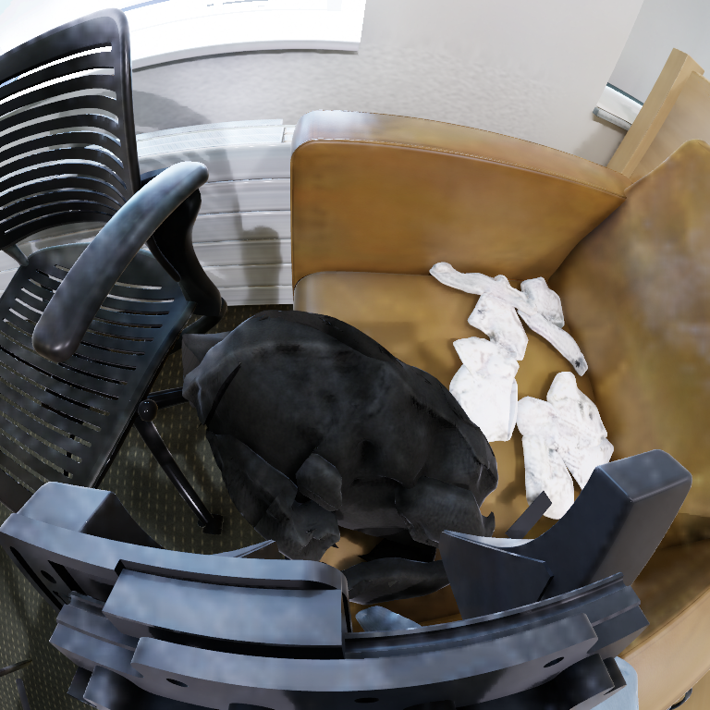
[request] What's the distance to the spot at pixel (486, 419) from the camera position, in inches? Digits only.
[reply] 16.6
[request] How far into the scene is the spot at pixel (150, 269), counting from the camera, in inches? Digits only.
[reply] 20.7
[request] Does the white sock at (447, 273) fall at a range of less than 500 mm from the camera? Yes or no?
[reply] No
